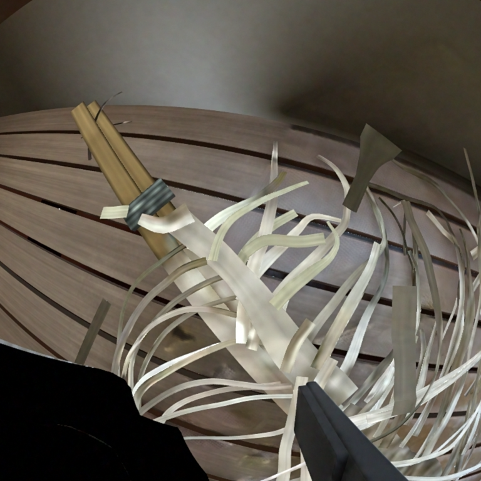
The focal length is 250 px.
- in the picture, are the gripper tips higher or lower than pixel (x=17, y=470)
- higher
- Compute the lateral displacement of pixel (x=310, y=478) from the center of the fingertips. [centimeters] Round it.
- 6 cm right
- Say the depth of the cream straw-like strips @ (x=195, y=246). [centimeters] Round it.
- 16 cm
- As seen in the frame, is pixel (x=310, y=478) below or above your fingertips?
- below
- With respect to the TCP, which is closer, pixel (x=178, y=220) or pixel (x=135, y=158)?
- pixel (x=178, y=220)
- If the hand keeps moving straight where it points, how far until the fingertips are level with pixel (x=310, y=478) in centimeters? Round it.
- 2 cm
